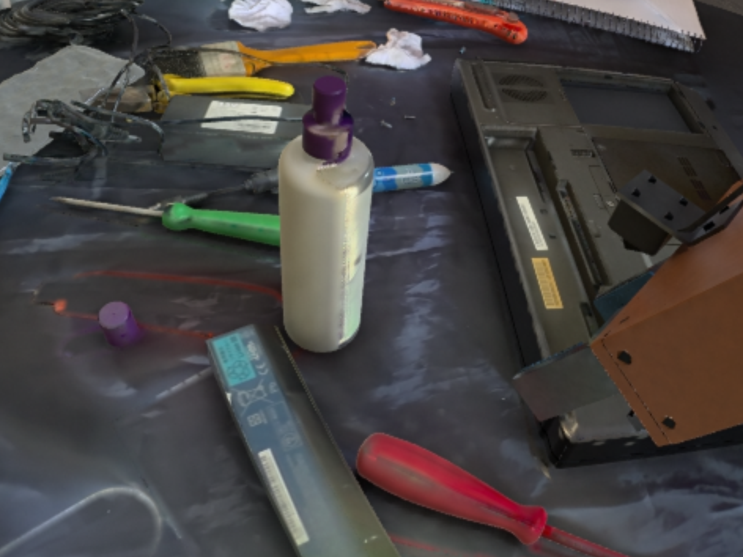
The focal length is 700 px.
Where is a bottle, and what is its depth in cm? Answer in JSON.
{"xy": [328, 258], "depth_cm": 34.8}
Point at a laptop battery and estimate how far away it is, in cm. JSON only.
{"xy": [246, 357], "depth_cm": 37.3}
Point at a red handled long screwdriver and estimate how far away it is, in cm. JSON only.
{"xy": [410, 464], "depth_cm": 34.2}
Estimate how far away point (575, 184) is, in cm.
49.0
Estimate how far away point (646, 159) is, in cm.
53.0
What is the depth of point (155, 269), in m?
0.430
